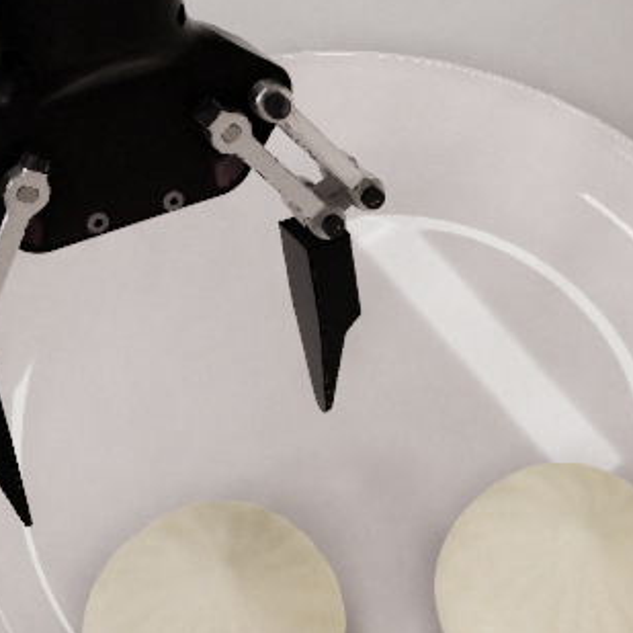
<question>Could you estimate how far the point at column 93, row 603 is from the camera?</question>
<answer>Maybe 49.5 cm.</answer>
<question>Could you estimate how far the point at column 296, row 371 is from the camera?</question>
<answer>The camera is 56.9 cm from the point at column 296, row 371.</answer>
<question>Depth-wise, which is further back, the point at column 599, row 541 or the point at column 252, row 277?</question>
<answer>That would be the point at column 252, row 277.</answer>
<question>Can you tell how far the point at column 242, row 128 is from the camera?</question>
<answer>The camera is 40.8 cm from the point at column 242, row 128.</answer>
<question>Estimate the camera's range to the point at column 275, row 367.</question>
<answer>That's 56.9 cm.</answer>
<question>Please report the distance between the lens and the point at column 62, row 123.</question>
<answer>The point at column 62, row 123 sits about 39.5 cm away.</answer>
<question>How far is the point at column 599, row 541 from the point at column 296, row 371?</question>
<answer>I get 13.2 cm.</answer>
